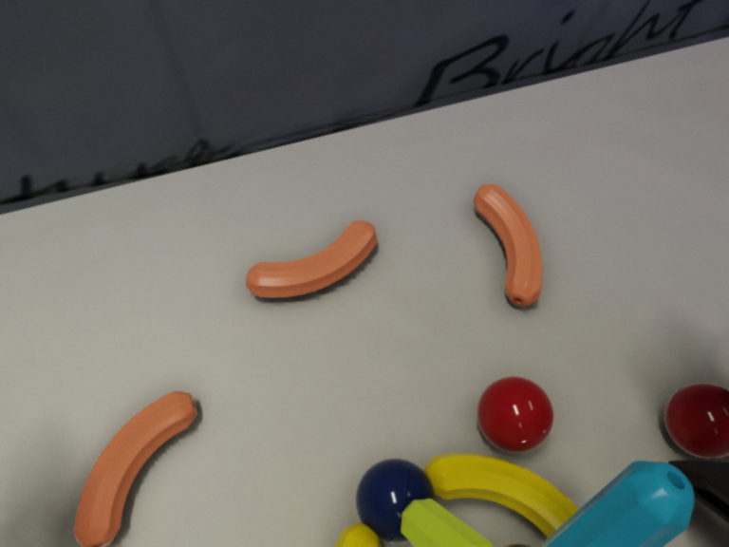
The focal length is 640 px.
Seen from the camera, the orange curved cylinder near [101, 507] lies at a depth of 272 mm.
From the lens, the surface at [622, 494] is about 165 mm away.
Weighing the surface at [535, 513] against the surface at [605, 493] for camera distance, the nearer is the surface at [605, 493].
Looking through the camera, the surface at [282, 275] is about 329 mm away.
The surface at [721, 439] appears at a camera distance of 289 mm.
The distance from the camera to the surface at [634, 496] is 162 mm.
